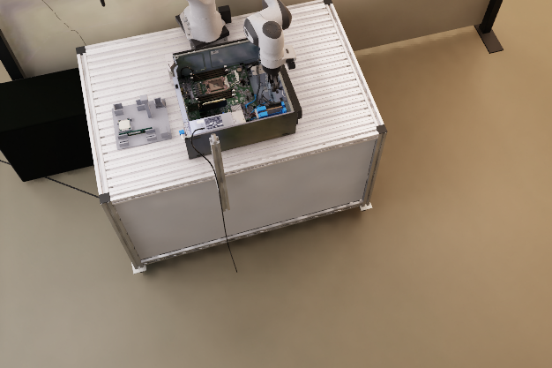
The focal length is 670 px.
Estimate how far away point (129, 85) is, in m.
2.900
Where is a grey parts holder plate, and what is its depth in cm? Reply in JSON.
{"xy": [141, 113], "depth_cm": 282.0}
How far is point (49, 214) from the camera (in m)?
3.424
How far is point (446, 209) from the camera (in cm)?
359.4
